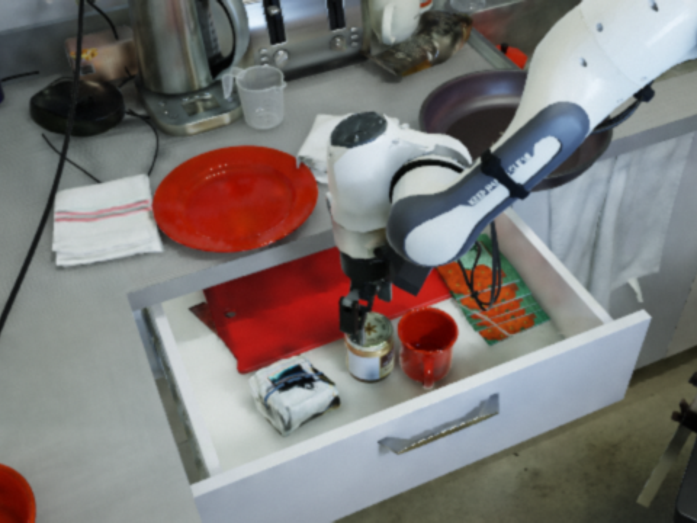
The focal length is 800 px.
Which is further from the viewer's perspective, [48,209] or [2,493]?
[48,209]

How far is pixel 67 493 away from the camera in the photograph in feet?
3.003

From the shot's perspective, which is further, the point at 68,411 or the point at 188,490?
the point at 68,411

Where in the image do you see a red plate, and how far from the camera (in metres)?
(209, 183), 1.309 metres

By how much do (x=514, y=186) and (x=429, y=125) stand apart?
0.536m

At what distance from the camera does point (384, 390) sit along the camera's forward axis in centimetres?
122.4

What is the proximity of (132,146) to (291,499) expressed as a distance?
0.688 metres

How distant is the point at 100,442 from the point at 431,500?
112.5cm

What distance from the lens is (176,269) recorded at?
1.171m

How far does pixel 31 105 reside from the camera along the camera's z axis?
1437 mm

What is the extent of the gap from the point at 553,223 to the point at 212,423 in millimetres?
715

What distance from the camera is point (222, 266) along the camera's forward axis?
46.47 inches

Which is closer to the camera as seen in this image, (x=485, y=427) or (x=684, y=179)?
(x=485, y=427)

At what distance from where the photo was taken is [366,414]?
119.3 centimetres

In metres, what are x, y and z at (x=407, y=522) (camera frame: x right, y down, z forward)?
(0.138, 0.609, 1.871)

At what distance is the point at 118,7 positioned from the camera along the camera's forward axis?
1.550m

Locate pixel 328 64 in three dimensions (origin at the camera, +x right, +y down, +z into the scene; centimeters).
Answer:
(-3.8, -37.8, 153.7)

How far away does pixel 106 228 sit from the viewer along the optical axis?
47.76 inches
